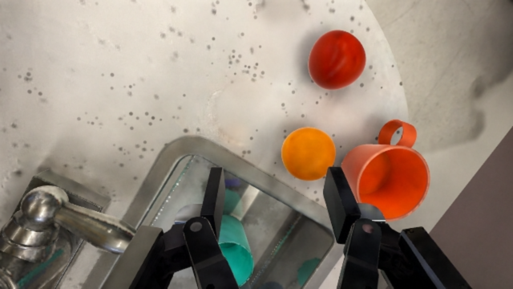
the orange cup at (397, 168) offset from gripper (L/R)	11 centimetres to the right
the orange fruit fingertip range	4 centimetres
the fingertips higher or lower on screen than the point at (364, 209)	higher
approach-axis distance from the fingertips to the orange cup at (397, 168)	5 centimetres
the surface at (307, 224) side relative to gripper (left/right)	right
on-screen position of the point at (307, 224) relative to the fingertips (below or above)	below
